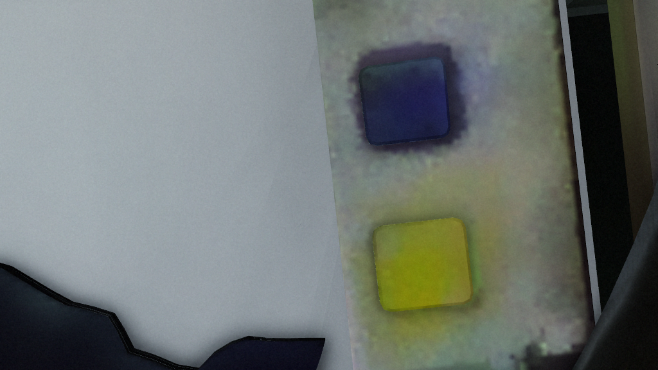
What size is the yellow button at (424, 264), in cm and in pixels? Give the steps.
True size ~ 2.7 cm
Opposite edges: (376, 270), (469, 259)
Size in pixels = sqrt((469 - 376)**2 + (270 - 259)**2) = 94 px
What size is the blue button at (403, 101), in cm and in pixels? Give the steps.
True size ~ 2.5 cm
Opposite edges: (362, 106), (447, 96)
Size in pixels = sqrt((447 - 362)**2 + (106 - 96)**2) = 86 px
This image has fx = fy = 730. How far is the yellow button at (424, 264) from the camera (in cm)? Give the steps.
Depth = focal length * true size / size in pixels = 730 * 2.7 / 94 = 21.0 cm
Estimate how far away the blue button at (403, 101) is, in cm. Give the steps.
Depth = focal length * true size / size in pixels = 730 * 2.5 / 86 = 21.2 cm
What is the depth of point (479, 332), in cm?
21.5
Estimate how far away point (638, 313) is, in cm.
19.4
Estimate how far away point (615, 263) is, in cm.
103.0
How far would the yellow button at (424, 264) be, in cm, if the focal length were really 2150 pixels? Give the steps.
Depth = focal length * true size / size in pixels = 2150 * 2.7 / 94 = 61.8 cm
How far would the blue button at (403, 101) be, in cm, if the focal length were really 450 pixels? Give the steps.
Depth = focal length * true size / size in pixels = 450 * 2.5 / 86 = 13.1 cm
